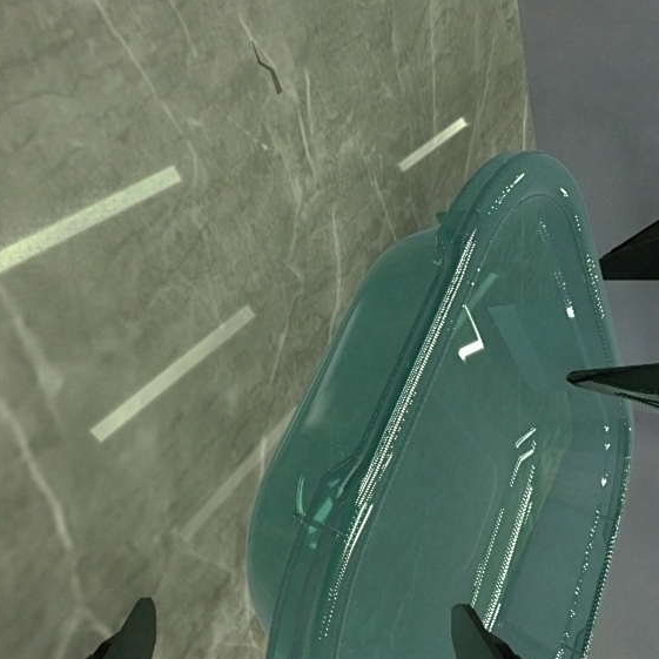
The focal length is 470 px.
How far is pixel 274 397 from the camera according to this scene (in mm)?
196

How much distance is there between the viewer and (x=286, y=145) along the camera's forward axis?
0.184m

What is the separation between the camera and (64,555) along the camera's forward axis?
14.0 centimetres

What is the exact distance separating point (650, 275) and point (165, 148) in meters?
0.342

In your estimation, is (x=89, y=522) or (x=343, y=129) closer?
(x=89, y=522)

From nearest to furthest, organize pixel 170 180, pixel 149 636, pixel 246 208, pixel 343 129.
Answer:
1. pixel 149 636
2. pixel 170 180
3. pixel 246 208
4. pixel 343 129

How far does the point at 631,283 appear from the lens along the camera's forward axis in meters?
0.459

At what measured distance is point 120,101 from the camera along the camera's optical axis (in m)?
0.136

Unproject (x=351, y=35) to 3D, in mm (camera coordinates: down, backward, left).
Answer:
(-128, -204, -9)

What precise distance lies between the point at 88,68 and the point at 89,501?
0.418 feet

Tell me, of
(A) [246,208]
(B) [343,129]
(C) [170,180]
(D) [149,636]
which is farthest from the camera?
(B) [343,129]

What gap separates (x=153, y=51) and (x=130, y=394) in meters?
0.107

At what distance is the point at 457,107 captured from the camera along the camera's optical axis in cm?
27.6

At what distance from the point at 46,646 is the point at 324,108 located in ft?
0.705

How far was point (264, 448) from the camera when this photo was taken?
19.6 cm

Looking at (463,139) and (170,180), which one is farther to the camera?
(463,139)

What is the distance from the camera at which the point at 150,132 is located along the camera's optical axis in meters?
0.144

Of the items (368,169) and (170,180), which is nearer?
(170,180)

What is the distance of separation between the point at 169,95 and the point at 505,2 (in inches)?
10.36

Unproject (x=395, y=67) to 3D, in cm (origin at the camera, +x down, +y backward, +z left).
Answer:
(-12.7, -22.9, -3.1)

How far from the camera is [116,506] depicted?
15.0cm

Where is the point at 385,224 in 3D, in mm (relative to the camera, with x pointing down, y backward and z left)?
(-53, -239, -28)
